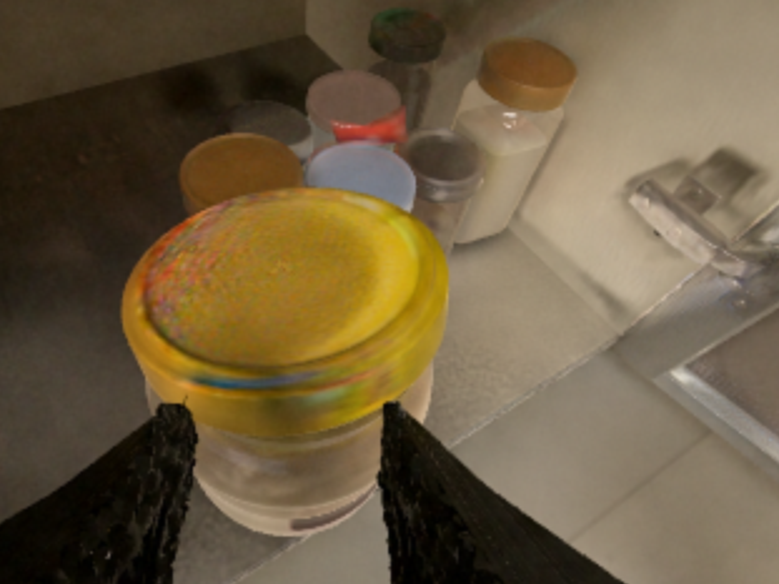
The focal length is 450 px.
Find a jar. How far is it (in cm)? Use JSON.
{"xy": [479, 116], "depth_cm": 32.4}
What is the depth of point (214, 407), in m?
0.130
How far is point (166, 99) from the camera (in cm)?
49.4
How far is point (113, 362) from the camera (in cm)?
33.3
